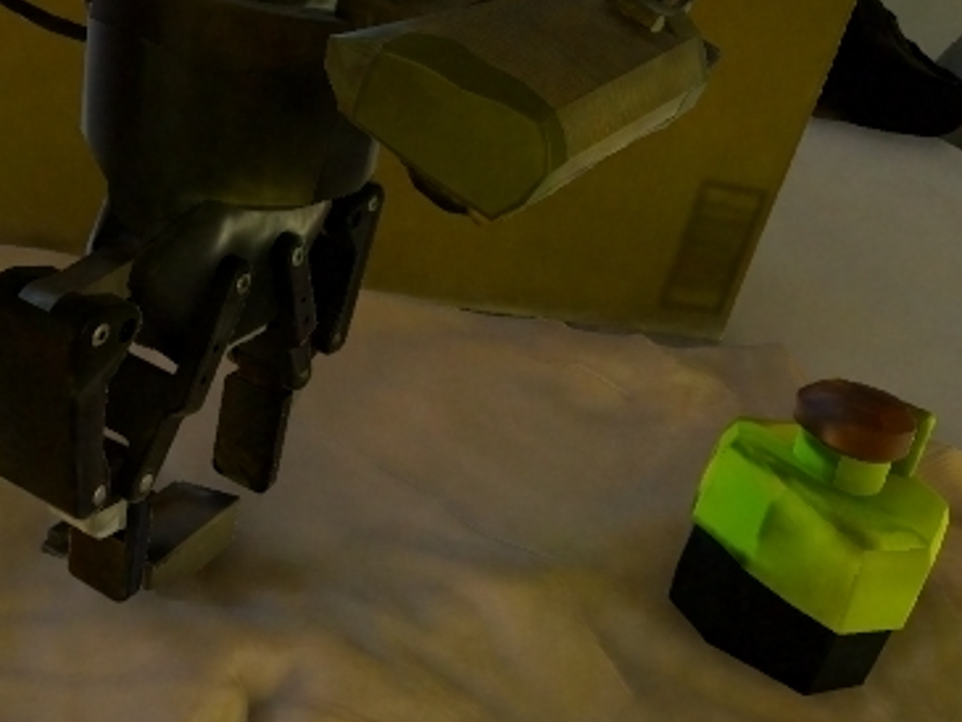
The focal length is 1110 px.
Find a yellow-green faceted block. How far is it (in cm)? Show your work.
Pixel: (792, 557)
Edges: (748, 666), (877, 390)
Span in pixels = √((877 − 748)² + (666 − 390)²) = 305 px
Real span ≈ 10.2 cm
Distance from the camera = focal length × real span / span in pixels = 1110 × 10.2 / 305 = 37.1 cm
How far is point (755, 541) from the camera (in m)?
0.36
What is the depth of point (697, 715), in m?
0.36
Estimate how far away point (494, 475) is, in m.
0.44
